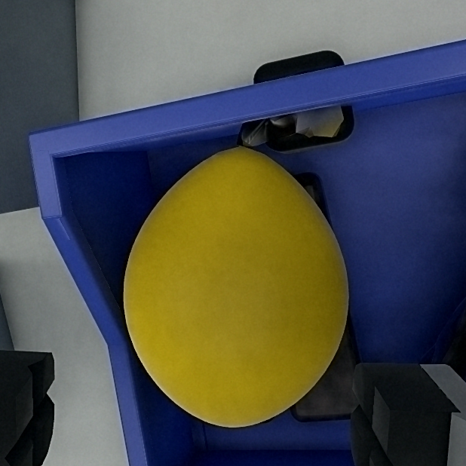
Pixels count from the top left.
* **the yellow lemon left/right from fingers:** right by 0.018 m
* **finger alignment to the spot at 80,102:** left by 0.058 m / up by 0.054 m
* **the yellow lemon forward separation from the gripper tips along the approach axis:** 0.041 m
* **TCP to the spot at 99,346 along tool axis:** 0.142 m
* **the spot at 99,346 horizontal side vs hand:** left
